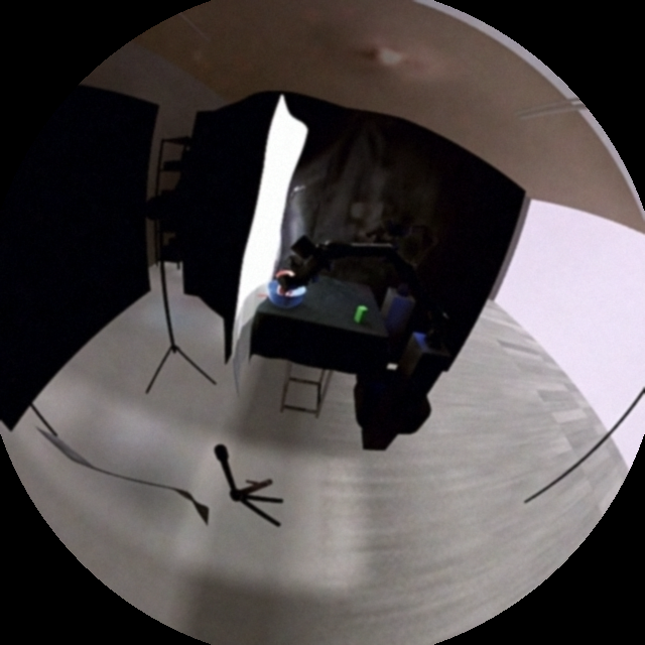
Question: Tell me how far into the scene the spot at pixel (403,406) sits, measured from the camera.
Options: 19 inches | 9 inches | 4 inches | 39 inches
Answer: 39 inches

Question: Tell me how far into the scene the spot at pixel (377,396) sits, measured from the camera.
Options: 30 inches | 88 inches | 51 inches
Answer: 51 inches

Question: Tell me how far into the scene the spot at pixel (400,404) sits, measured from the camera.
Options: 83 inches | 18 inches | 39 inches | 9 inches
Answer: 39 inches

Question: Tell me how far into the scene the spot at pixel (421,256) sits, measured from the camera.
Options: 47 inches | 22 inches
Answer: 47 inches

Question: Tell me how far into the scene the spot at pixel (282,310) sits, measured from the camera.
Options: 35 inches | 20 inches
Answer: 35 inches

